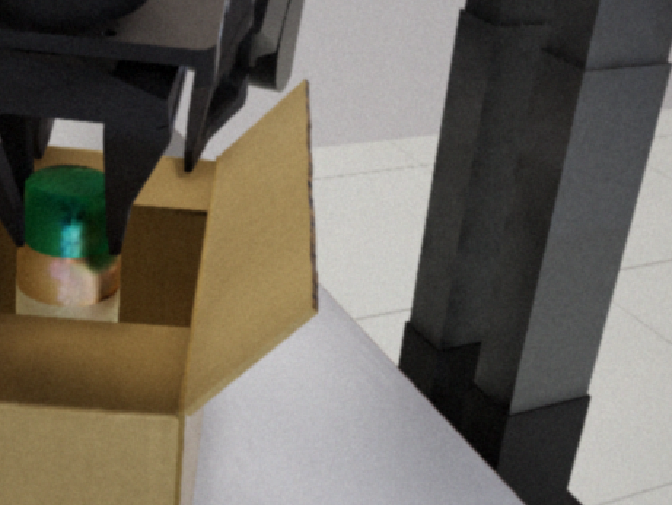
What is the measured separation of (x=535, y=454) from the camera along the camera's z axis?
2.896ft

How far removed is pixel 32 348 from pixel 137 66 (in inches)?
3.72

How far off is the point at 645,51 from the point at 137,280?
0.395 metres

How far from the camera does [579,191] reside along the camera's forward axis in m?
0.776

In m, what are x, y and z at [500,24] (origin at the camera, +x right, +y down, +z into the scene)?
(0.115, -0.159, 0.803)

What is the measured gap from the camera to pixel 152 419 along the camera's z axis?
330mm

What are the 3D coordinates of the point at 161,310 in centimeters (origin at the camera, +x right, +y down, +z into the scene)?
(-8.2, 2.7, 53.4)

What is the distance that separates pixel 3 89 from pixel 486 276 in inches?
24.19

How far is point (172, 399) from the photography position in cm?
33.9

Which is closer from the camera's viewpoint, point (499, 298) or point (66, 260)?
point (66, 260)

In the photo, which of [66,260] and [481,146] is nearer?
[66,260]

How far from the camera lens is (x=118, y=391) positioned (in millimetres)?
339

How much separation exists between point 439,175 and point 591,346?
17.3 centimetres

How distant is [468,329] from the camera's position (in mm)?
925

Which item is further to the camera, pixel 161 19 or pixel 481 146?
pixel 481 146

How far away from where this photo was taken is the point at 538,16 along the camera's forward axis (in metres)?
0.817

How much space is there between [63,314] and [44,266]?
0.019 meters

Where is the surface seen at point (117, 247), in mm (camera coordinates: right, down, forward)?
(-77, -2, 402)

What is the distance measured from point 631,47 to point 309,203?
1.421 ft

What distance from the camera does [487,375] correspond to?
865mm

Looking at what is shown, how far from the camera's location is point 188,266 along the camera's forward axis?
52.4 centimetres

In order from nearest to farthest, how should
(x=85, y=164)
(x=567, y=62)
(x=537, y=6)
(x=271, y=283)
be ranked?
(x=271, y=283), (x=85, y=164), (x=567, y=62), (x=537, y=6)

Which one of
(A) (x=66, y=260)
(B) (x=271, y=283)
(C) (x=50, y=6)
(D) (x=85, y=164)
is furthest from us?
(D) (x=85, y=164)
